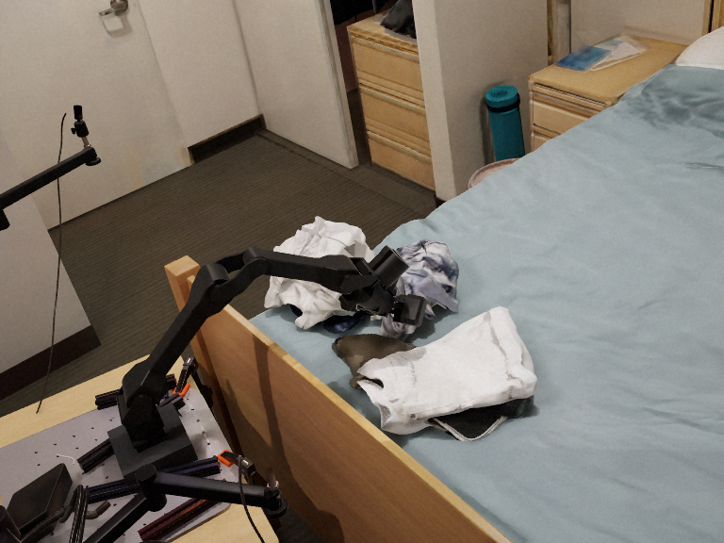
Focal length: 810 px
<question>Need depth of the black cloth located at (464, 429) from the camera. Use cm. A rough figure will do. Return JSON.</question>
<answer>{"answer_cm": 157}</answer>
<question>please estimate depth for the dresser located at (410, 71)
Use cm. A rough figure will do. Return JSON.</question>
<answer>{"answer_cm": 354}</answer>
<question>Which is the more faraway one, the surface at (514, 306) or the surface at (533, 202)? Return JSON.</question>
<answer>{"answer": "surface at (533, 202)"}</answer>
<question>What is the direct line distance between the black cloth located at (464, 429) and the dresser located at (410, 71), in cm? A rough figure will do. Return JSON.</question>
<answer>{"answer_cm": 229}</answer>
